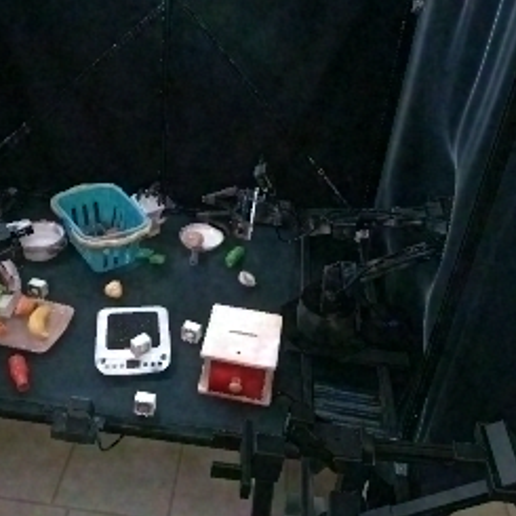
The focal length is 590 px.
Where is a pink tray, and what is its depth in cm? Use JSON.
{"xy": [55, 331], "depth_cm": 129.5}
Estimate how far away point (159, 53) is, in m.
1.556
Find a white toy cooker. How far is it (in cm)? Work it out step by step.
Position in the image: (142, 319)
Edge pixels: (97, 342), (170, 342)
Size in pixels = 170 - 97 = 73 px
Actual size ≈ 15.3 cm
Distance = focal length · actual size / size in pixels = 590 · 15.3 / 73 = 123.7 cm
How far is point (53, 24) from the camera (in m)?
1.545
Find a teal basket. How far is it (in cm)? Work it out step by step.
Position in the image: (62, 207)
Edge pixels: (73, 244), (130, 200)
Size in pixels = √((130 - 73)² + (244 - 200)²) = 72 px
Actual size ≈ 18.3 cm
Distance = focal length · actual size / size in pixels = 590 · 18.3 / 72 = 150.0 cm
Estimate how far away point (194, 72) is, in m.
1.572
